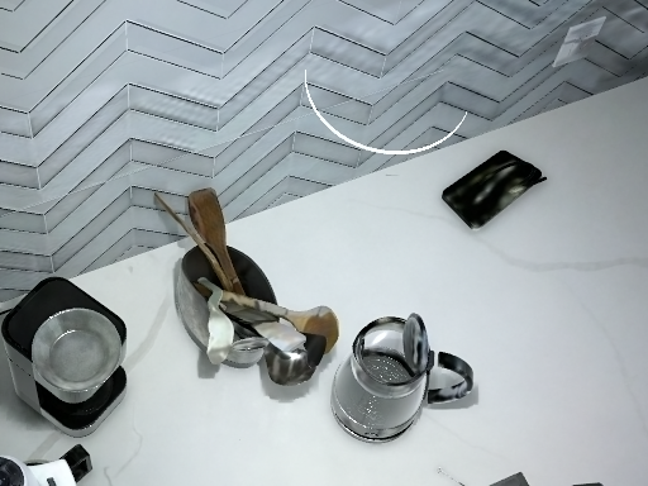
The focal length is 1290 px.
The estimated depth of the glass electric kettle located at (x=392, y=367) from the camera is 2.25 m.
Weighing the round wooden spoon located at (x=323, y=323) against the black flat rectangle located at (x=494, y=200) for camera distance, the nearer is the round wooden spoon.
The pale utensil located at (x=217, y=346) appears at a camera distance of 2.11 m.
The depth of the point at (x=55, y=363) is 1.96 m.
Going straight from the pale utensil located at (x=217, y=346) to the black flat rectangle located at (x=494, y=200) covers 0.66 m.
